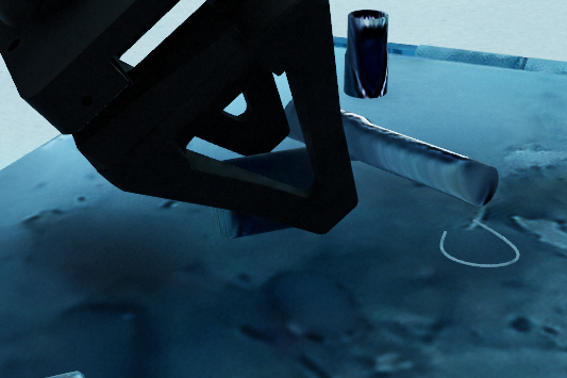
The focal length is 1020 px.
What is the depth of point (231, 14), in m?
0.248
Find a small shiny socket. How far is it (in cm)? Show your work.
Location: (362, 71)
Endpoints: (364, 98), (369, 9)
Size in the image = √((369 − 364)² + (98 − 9)²) = 89 px
True size ≈ 3.6 cm
Depth = focal length × true size / size in the image = 1020 × 3.6 / 89 = 41.3 cm
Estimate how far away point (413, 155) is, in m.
0.336
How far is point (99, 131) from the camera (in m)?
0.232
